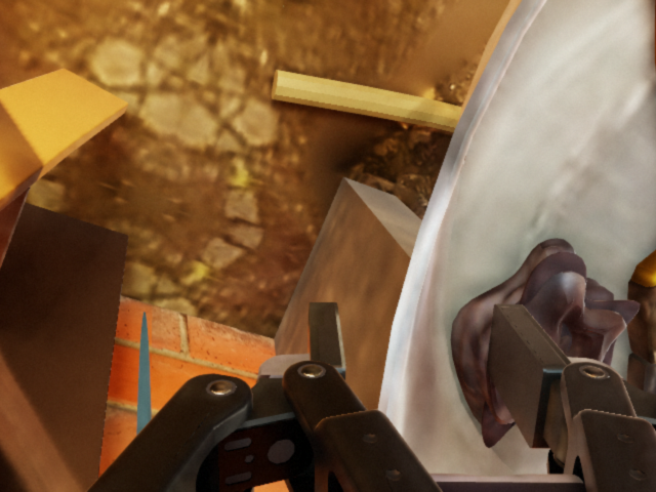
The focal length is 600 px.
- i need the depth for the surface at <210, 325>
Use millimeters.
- approx. 1195 millimeters
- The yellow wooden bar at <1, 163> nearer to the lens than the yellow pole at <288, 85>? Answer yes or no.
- yes
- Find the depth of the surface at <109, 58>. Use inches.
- approx. 38.6 inches
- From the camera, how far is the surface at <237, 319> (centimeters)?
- approx. 122.7 centimeters
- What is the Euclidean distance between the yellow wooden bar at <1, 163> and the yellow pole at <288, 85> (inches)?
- approx. 21.8 inches
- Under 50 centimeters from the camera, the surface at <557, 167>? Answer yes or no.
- yes
